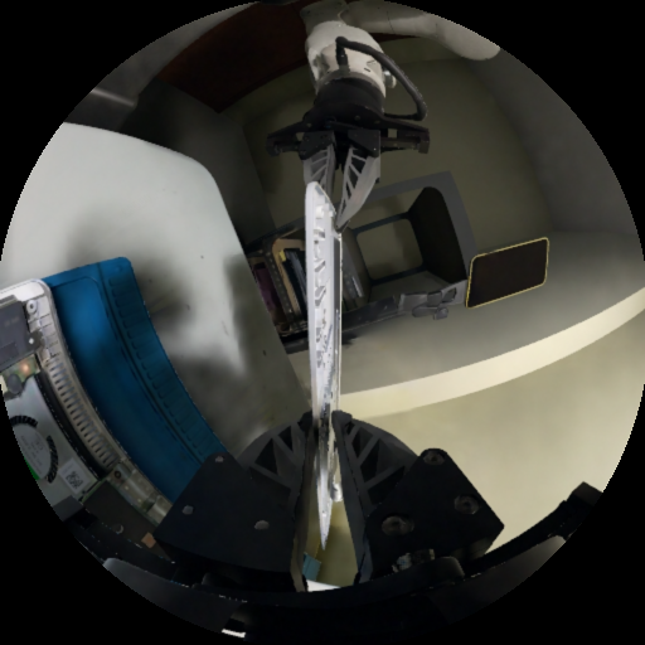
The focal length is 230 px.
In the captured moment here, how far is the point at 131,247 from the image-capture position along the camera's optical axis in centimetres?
10.5

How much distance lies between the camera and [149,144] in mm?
112

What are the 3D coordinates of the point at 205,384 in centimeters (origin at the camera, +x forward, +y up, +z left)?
(14.3, -4.5, 8.4)

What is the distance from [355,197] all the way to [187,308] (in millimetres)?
143

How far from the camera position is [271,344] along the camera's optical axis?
23.7cm

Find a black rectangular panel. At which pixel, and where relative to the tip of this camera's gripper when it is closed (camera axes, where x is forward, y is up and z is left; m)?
[484, 270], offset (0.150, 0.128, -0.232)

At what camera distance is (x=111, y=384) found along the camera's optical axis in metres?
0.077

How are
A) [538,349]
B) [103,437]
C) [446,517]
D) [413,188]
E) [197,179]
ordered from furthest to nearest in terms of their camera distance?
[413,188] > [538,349] > [197,179] > [103,437] > [446,517]

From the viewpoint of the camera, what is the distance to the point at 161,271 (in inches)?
5.03

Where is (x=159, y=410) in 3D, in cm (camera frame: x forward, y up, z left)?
(9.9, -5.0, 9.4)

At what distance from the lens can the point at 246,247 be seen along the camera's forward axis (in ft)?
2.585

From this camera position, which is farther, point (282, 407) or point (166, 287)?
point (282, 407)

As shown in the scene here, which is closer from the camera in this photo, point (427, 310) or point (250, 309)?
point (250, 309)

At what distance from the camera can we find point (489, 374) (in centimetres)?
32.7

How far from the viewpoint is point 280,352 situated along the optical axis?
0.817 feet

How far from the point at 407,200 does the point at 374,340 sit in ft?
5.090

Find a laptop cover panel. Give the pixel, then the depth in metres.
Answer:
(318,305), 0.070 metres

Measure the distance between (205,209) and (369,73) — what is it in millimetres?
225

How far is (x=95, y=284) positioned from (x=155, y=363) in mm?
60
